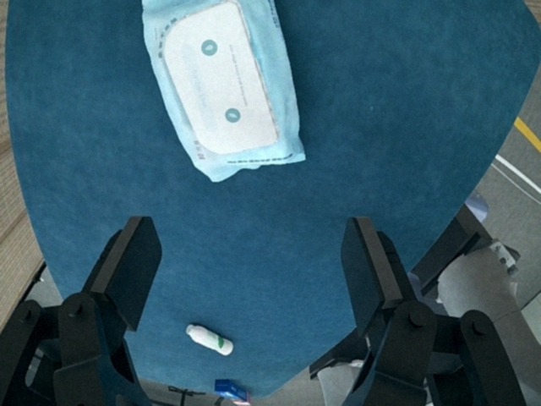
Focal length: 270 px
Operator: What is the direct line distance between the surface at x=138, y=83 and the white small bottle at x=224, y=344? [millimeters] Tell me briefly.
Robot: Just about 540 mm.
Operator: What is the direct line distance between the surface at x=164, y=293 and the surface at x=396, y=51? [millimeters] Tell me briefly.
Robot: Just about 530 mm.
Operator: What is the direct line distance between the surface at x=58, y=117 and the surface at x=483, y=8? [millimeters] Tell me briefly.
Robot: Just about 543 mm.
Operator: What is the direct line distance between the surface at x=136, y=48 and the surface at x=142, y=325? [millimeters] Tell me briefly.
Robot: Just about 591 mm.
Operator: Need to know how much deeper the surface at x=58, y=117 is than the surface at x=396, y=51. [millimeters] Tell me briefly.
Robot: The surface at x=58, y=117 is 36 mm farther back.
Operator: Looking at this photo, would you say the surface at x=136, y=48 is nearer to the camera than the white small bottle at x=224, y=344?
Robot: Yes
